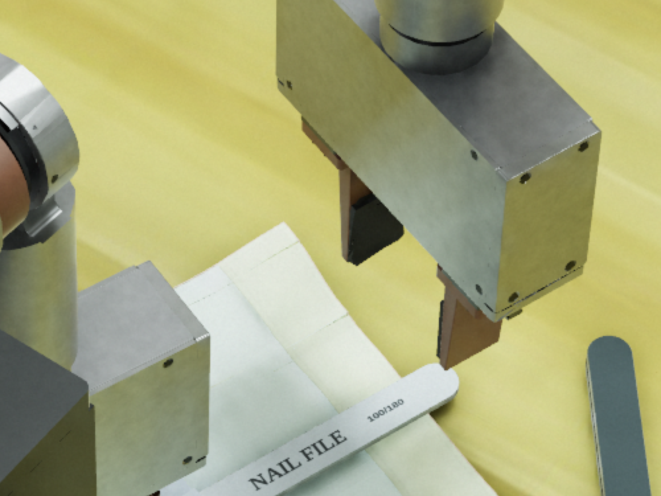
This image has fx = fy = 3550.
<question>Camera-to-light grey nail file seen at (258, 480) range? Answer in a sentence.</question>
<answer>The depth of the light grey nail file seen at (258, 480) is 1.47 m.</answer>
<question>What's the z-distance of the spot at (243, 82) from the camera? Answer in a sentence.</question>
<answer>The photo places the spot at (243, 82) at a depth of 1.62 m.</answer>
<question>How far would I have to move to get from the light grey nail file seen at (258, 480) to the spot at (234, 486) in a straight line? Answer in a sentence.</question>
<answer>A string stretched from the light grey nail file seen at (258, 480) to the spot at (234, 486) would measure 0.01 m.</answer>
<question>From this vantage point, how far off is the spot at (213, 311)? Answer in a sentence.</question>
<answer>The spot at (213, 311) is at a depth of 1.52 m.</answer>
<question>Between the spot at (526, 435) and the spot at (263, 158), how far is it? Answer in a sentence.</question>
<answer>In the real scene, the spot at (263, 158) and the spot at (526, 435) are separated by 0.19 m, point to point.</answer>
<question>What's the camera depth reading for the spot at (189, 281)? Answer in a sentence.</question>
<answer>The z-distance from the camera to the spot at (189, 281) is 1.53 m.</answer>
